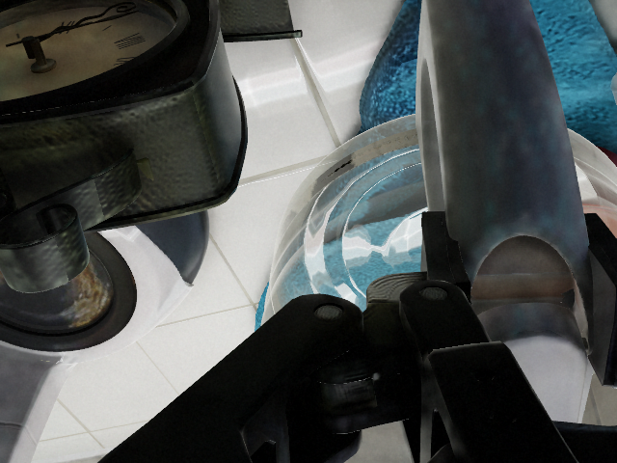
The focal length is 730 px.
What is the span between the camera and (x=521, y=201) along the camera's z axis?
0.147 meters

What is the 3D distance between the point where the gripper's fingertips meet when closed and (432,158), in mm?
58

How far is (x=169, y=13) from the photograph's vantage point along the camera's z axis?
0.326 meters

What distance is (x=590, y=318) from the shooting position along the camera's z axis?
146mm

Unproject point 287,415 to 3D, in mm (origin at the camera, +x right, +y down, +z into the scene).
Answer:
(-3, 30, 121)

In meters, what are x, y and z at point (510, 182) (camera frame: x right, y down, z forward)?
(0.041, -0.010, 0.149)

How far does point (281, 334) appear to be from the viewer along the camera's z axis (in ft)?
0.380

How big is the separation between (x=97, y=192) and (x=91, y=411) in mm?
483

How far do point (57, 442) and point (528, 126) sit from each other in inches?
26.02

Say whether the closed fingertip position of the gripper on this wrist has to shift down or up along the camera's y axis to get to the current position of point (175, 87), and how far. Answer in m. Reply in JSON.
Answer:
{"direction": "up", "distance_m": 0.051}

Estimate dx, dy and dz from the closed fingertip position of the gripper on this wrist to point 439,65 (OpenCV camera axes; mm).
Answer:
(-15, -44, 2)

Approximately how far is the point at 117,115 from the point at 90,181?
24 mm

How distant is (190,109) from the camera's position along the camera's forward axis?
0.794 feet

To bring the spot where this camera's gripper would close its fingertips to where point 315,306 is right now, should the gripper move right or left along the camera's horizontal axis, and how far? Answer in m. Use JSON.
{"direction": "left", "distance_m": 0.044}

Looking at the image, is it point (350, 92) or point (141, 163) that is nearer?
point (141, 163)

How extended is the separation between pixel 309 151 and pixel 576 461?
38.9 centimetres

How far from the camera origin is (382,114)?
41.4 centimetres

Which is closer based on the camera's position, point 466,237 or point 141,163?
point 466,237

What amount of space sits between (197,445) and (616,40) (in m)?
0.380

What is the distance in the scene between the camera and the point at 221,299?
55.7cm

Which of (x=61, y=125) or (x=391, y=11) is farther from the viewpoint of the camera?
(x=391, y=11)

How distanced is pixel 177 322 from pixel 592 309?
46.5 cm

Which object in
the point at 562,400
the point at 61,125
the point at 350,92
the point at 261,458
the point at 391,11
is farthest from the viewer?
the point at 350,92

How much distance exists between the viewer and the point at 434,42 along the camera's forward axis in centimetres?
17.9

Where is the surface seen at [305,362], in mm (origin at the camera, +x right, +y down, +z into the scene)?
(-1, 20, 111)

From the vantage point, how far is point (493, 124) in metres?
0.155

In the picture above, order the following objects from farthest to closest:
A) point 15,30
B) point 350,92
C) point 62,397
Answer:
point 62,397
point 350,92
point 15,30
